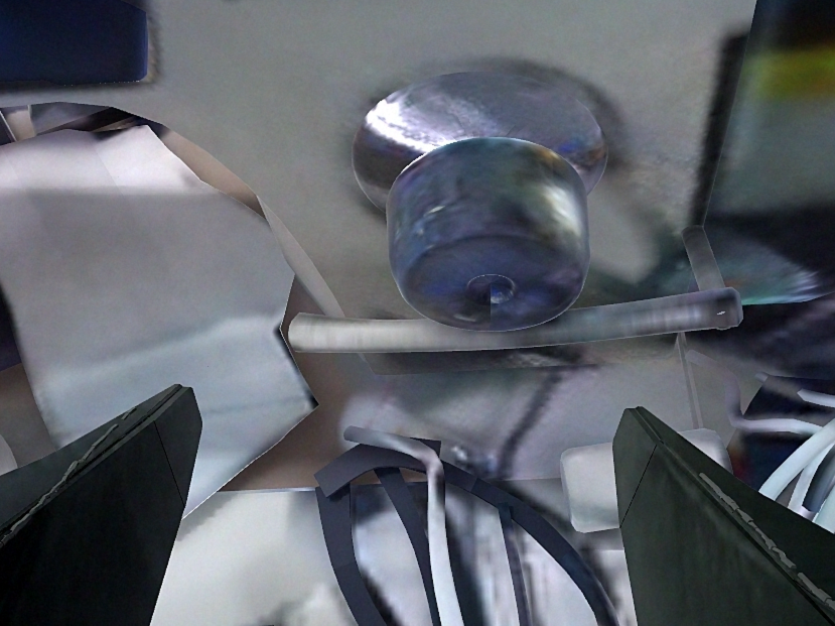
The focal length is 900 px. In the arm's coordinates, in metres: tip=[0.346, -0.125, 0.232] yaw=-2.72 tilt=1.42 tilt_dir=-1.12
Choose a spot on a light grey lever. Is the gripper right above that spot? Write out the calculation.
Light grey lever: at (655, 314)
Spot straight below the gripper: (468, 609)
Offset right in the picture: about 0.048 m
Offset up in the picture: about 0.048 m
Picture right, in the arm's axes = (cos(yaw), sin(yaw)) = (cos(-2.72), sin(-2.72)) = (-0.912, -0.409)
Picture up, in the arm's axes = (-sin(yaw), cos(yaw)) = (0.409, -0.912)
Move = offset right * picture right + offset up * picture up = 0.048 * (-0.912, -0.409) + 0.048 * (0.409, -0.912) = (-0.024, -0.063) m
Goal = tip + move = (0.346, -0.125) + (-0.024, -0.063) = (0.322, -0.188) m
Length of the move = sqrt((-0.024)^2 + (-0.063)^2) = 0.067 m
Lined up (within 0.02 m)? 0.067 >= 0.02, so no
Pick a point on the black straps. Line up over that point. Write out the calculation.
Black straps: at (363, 607)
Spot straight below the gripper: (468, 609)
Offset right in the picture: about -0.030 m
Offset up in the picture: about -0.001 m
Picture right, in the arm's axes = (cos(yaw), sin(yaw)) = (cos(-2.72), sin(-2.72)) = (-0.912, -0.409)
Picture up, in the arm's axes = (-sin(yaw), cos(yaw)) = (0.409, -0.912)
Move = offset right * picture right + offset up * picture up = -0.030 * (-0.912, -0.409) + (-0.001) * (0.409, -0.912) = (0.027, 0.013) m
Goal = tip + move = (0.346, -0.125) + (0.027, 0.013) = (0.373, -0.112) m
Length of the move = sqrt(0.027^2 + 0.013^2) = 0.030 m
Lined up before moving (within 0.02 m)? 0.030 >= 0.02, so no
